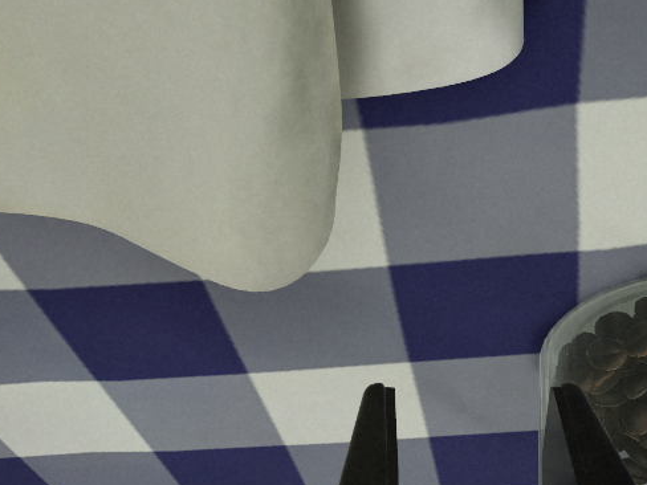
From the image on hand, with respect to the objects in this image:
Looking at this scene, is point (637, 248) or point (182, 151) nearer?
point (182, 151)

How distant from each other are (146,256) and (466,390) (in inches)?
3.70

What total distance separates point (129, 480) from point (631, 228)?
7.12 inches

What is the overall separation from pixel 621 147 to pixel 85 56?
0.343 feet

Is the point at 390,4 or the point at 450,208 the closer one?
the point at 390,4

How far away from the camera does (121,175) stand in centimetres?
13.8

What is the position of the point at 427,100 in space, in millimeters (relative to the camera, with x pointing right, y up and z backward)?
(18, 25, -177)

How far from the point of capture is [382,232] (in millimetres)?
209

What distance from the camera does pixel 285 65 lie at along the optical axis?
117mm

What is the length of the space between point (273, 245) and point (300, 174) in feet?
0.043

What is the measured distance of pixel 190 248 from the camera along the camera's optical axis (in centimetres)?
14.5

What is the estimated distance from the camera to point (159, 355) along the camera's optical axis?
253mm

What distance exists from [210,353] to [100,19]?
0.480ft

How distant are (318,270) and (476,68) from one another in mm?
81

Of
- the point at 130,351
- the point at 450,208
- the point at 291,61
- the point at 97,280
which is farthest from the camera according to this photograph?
the point at 130,351

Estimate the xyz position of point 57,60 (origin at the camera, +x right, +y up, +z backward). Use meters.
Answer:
(-0.032, 0.022, -0.125)

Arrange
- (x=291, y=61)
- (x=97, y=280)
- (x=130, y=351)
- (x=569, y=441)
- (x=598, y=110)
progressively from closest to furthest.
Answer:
(x=569, y=441), (x=291, y=61), (x=598, y=110), (x=97, y=280), (x=130, y=351)

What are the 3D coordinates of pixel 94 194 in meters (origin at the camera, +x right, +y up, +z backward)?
(-0.032, 0.007, -0.146)

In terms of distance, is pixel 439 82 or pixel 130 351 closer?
pixel 439 82

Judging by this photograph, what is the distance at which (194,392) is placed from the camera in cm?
26.8

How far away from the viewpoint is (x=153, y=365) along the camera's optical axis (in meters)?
0.257

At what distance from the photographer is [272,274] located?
146 millimetres

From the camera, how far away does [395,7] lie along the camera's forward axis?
137 millimetres
